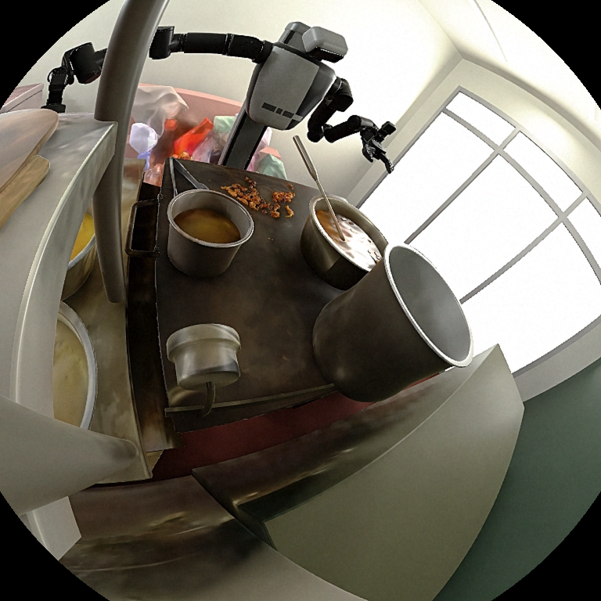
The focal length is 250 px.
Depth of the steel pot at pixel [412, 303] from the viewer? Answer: About 50.8 cm.
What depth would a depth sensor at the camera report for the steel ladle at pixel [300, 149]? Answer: The camera is 58.1 cm from the steel ladle at pixel [300, 149].
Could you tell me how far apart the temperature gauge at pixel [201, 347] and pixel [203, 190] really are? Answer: My estimate is 32.5 cm.
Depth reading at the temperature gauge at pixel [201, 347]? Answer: Looks like 24.0 cm.
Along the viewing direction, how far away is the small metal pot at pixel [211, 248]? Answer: It's 36.5 cm away.
